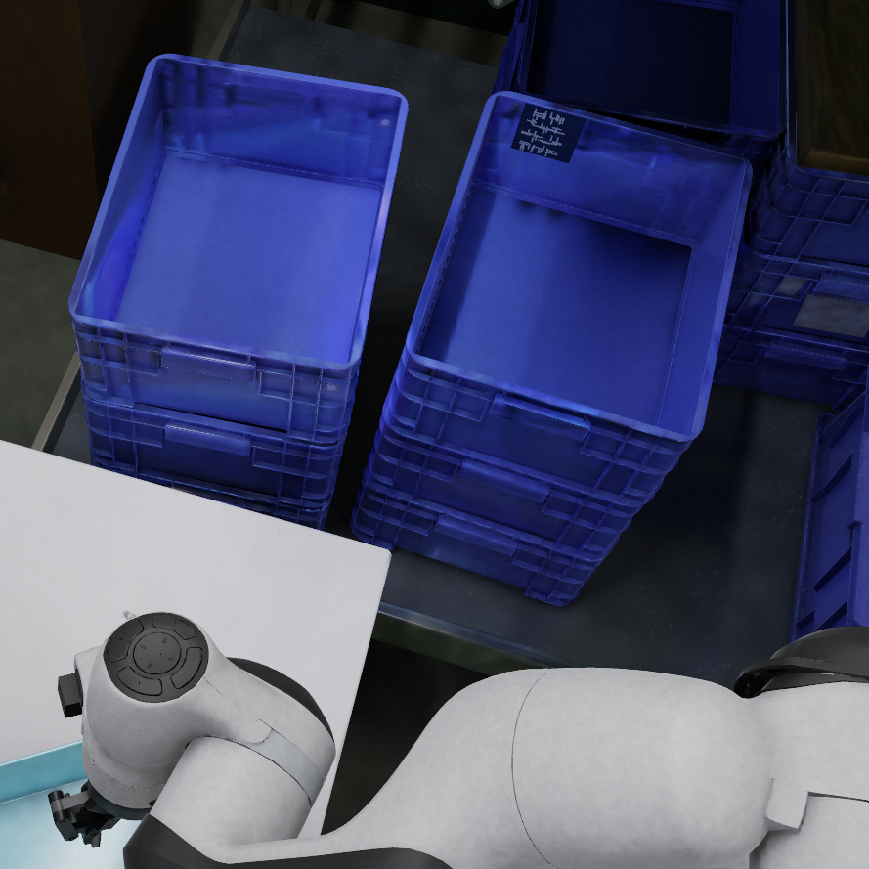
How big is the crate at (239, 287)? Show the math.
Actual span ≈ 43.3 cm
Opposite edges: (199, 414), (264, 68)
Span in the image = √((264 - 199)² + (414 - 68)²) = 352 px
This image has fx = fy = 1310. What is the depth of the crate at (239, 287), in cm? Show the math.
Distance = focal length · actual span / span in the image = 1310 · 43.3 / 352 = 161.1 cm
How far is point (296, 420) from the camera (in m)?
1.47
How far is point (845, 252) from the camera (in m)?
1.64
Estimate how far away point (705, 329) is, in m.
1.45
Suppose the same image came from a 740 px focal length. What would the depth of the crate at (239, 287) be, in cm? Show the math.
Distance = focal length · actual span / span in the image = 740 · 43.3 / 352 = 91.0 cm
